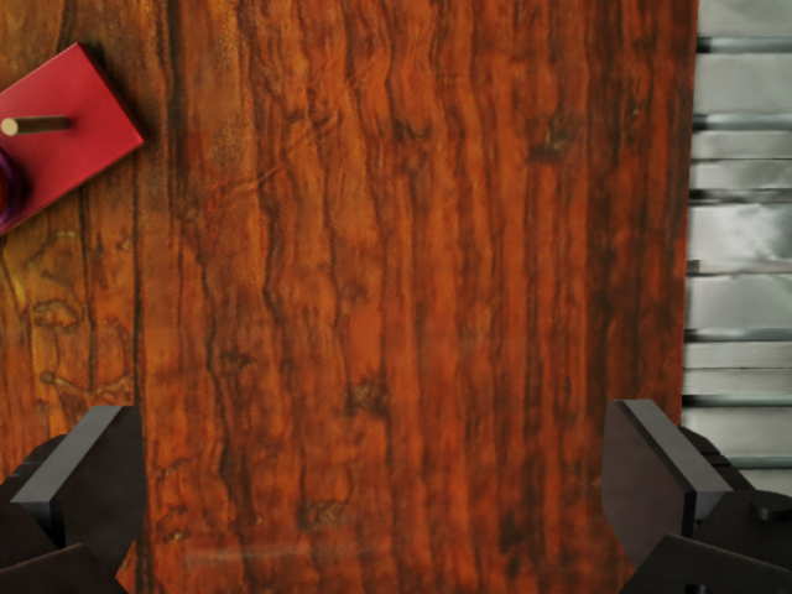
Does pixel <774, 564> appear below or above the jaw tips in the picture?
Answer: below
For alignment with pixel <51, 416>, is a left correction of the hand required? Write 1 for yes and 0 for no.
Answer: 1
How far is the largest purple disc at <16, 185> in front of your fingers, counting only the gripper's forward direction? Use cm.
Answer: about 30.1 cm
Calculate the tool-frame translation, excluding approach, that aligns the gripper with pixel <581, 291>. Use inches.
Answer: 4.6 in to the right / 2.0 in down
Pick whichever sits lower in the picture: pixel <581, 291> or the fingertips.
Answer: the fingertips
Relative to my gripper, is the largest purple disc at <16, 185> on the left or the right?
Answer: left
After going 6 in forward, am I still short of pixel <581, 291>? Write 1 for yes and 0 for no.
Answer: 1
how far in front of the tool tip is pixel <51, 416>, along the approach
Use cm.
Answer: about 32.1 cm
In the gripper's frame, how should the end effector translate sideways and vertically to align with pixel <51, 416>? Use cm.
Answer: 18.7 cm to the left / 12.4 cm down
